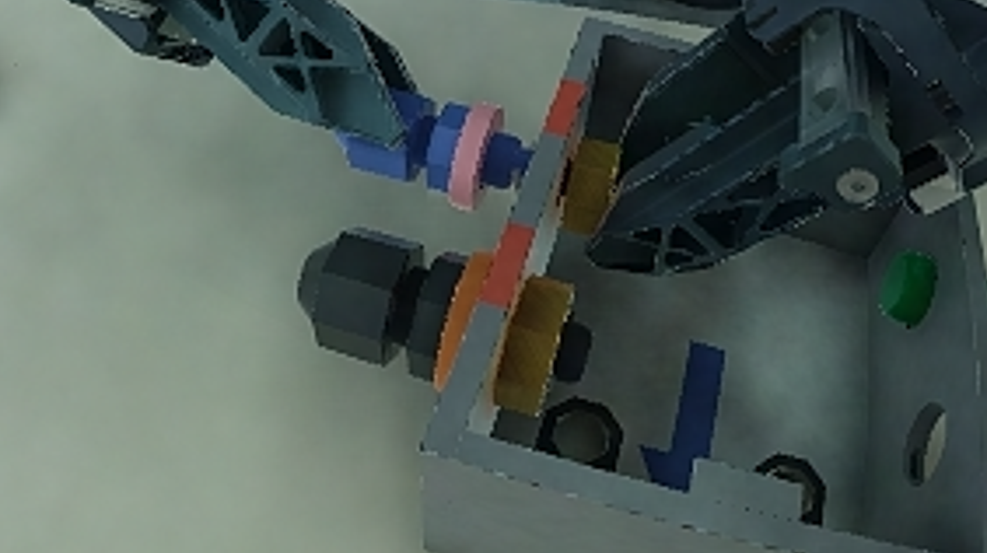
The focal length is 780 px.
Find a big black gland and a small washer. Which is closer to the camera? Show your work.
Big black gland: pixel (355, 313), depth ≈ 15.7 cm
Small washer: pixel (477, 141), depth ≈ 18.3 cm
Depths: 15.7 < 18.3
Answer: big black gland
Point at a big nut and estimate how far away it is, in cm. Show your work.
Position in the image: (523, 362)
Endpoints: (512, 408), (550, 280)
Span in the image = √((550 - 512)² + (408 - 280)²) = 134 px
True span ≈ 2.7 cm
Depth = focal length · true span / span in the image = 780 · 2.7 / 134 = 15.7 cm
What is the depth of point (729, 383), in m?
0.193
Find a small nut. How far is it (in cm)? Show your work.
Position in the image: (589, 204)
Endpoints: (580, 234), (601, 140)
Span in the image = √((601 - 580)² + (234 - 140)²) = 96 px
True span ≈ 2.3 cm
Depth = focal length · true span / span in the image = 780 · 2.3 / 96 = 18.7 cm
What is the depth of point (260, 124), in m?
0.252
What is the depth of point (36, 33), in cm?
28.7
